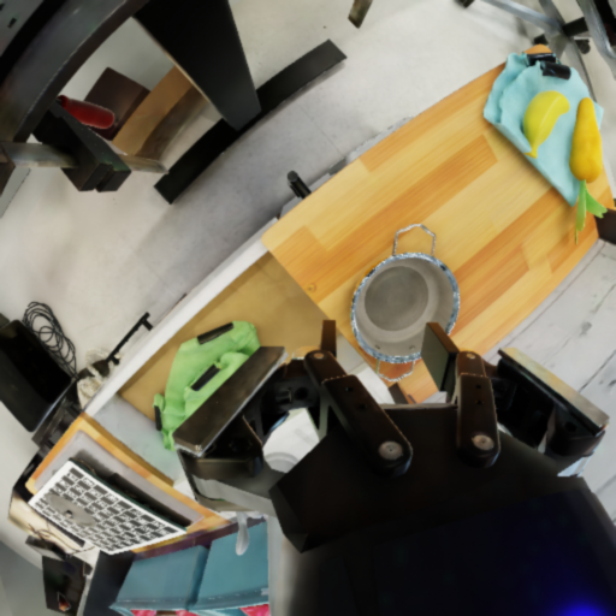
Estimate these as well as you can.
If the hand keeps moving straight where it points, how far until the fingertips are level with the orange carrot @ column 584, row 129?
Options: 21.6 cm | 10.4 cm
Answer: 10.4 cm
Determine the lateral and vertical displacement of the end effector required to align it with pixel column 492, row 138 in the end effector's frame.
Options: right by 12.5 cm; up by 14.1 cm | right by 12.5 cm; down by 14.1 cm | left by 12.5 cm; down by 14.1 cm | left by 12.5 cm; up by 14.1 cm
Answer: right by 12.5 cm; up by 14.1 cm
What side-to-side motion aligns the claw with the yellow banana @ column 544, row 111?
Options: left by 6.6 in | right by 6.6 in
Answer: right by 6.6 in
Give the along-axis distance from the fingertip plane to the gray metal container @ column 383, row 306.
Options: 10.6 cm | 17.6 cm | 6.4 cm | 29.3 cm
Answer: 10.6 cm
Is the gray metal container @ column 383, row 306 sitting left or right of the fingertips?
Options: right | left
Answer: right
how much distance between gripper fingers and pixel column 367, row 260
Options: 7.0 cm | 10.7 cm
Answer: 10.7 cm
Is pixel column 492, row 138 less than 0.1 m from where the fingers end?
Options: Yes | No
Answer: No
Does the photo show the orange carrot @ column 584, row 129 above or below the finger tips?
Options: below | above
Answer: above
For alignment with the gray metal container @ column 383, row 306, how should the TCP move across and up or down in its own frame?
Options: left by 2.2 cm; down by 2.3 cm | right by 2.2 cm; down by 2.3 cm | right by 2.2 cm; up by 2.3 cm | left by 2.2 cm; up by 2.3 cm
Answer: right by 2.2 cm; down by 2.3 cm
